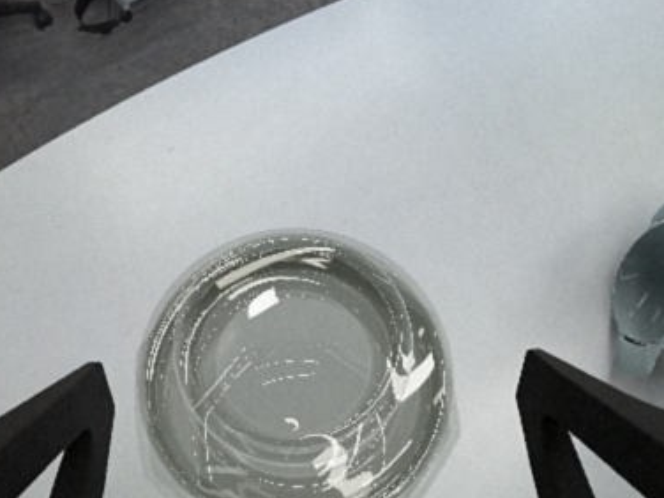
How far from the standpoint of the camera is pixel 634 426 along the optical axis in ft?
0.24

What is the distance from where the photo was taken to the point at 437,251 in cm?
35.0

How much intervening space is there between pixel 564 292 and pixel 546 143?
0.12 metres

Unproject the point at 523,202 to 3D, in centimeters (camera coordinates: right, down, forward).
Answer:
(12.9, -3.1, 37.0)

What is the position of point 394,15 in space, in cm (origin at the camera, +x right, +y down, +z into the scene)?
(5.3, -19.5, 45.0)

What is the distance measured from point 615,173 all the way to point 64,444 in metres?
0.40

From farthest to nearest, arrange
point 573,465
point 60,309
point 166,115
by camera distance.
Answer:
point 166,115
point 60,309
point 573,465

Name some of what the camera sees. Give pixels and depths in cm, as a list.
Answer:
- blue-grey plastic funnel [652,281]: 33.9 cm
- clear jar lid [345,338]: 13.9 cm

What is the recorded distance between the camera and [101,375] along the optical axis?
0.362 feet

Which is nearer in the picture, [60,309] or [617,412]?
[617,412]

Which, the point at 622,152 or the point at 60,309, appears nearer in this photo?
the point at 60,309

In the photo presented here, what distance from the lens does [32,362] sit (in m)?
0.30

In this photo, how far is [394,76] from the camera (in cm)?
41.6

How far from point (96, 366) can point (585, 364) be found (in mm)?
296

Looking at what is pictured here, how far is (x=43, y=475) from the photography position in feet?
0.90

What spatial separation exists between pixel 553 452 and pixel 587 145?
34.9 cm

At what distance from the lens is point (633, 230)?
36.4cm

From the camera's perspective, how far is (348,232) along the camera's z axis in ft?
1.16
